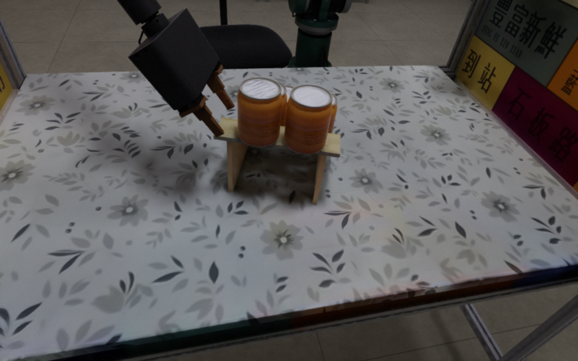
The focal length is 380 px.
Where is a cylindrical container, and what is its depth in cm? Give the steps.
Pixel: (312, 104)
Edge pixels: (300, 153), (314, 84)
Apparent size = √((314 − 300)² + (153 − 84)²) = 70 px
Real size ≈ 10.3 cm
Distance = focal length × real size / apparent size = 380 × 10.3 / 70 = 55.9 cm
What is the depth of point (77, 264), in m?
0.545
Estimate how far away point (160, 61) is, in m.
0.469
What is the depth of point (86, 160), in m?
0.704
